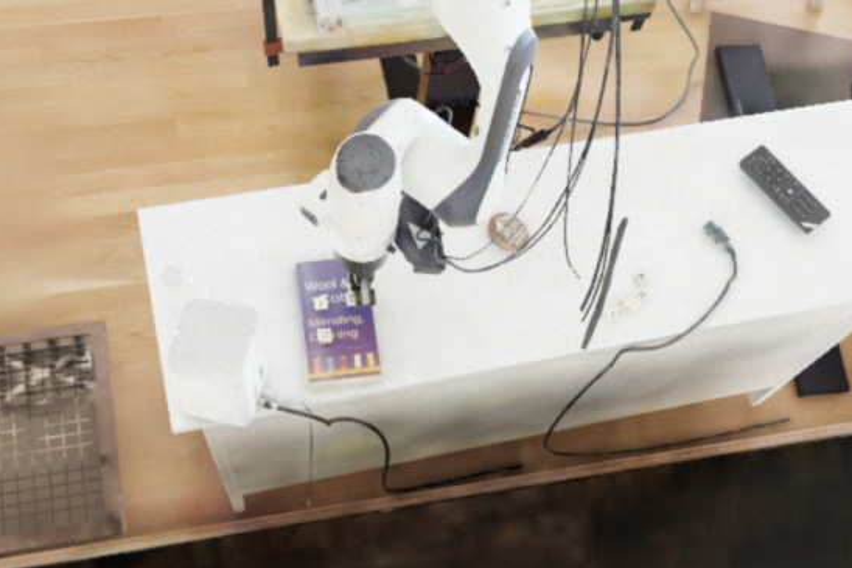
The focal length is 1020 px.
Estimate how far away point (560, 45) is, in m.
2.49
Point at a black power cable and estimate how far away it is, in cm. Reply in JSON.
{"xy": [709, 229], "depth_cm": 161.9}
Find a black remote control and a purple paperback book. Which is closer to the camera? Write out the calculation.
Black remote control: at (799, 198), depth ~ 164.2 cm
Purple paperback book: at (347, 366), depth ~ 146.5 cm
Depths: 146.5 < 164.2
Closer to the camera: purple paperback book
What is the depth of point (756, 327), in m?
1.67
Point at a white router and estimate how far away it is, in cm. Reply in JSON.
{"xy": [232, 372], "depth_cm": 125.2}
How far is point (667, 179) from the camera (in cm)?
166.4
